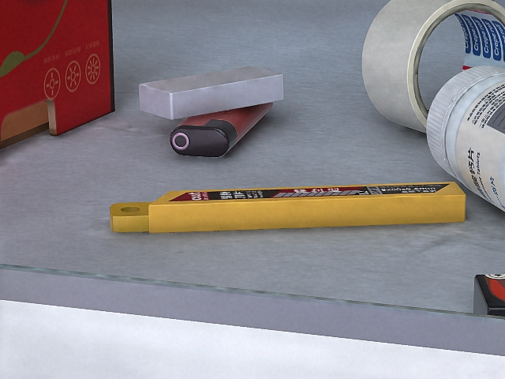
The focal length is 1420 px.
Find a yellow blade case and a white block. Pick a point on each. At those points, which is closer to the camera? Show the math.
Yellow blade case: pixel (225, 208), depth ~ 42.1 cm
White block: pixel (240, 84), depth ~ 52.5 cm
Compare the depths: 42.1 < 52.5
Closer to the camera: yellow blade case
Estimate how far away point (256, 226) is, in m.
0.423
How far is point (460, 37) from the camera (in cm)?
75.2
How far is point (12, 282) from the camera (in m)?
0.265
